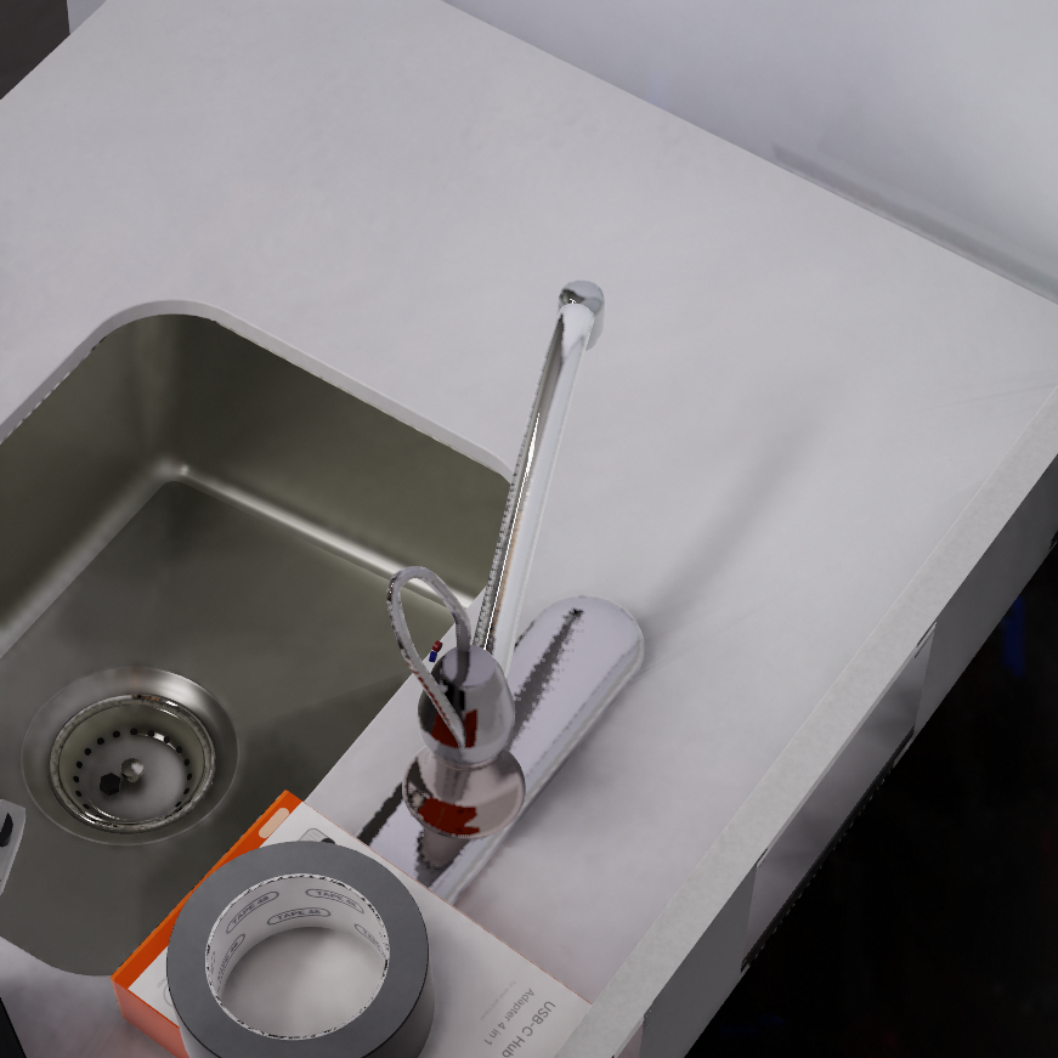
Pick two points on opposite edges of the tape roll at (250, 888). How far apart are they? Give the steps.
Real size ≈ 11.4 cm
Edge pixels: (172, 1002), (430, 959)
Apparent size = √((430 - 172)² + (1002 - 959)²) = 262 px
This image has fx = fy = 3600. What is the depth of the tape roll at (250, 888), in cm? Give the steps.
Distance from the camera = focal length · real size / apparent size = 3600 · 11.4 / 262 = 156.6 cm
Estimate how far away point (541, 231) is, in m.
1.982
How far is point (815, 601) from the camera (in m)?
1.840
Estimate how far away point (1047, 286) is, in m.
1.966
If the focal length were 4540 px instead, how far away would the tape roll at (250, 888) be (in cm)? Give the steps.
Distance from the camera = focal length · real size / apparent size = 4540 · 11.4 / 262 = 197.5 cm
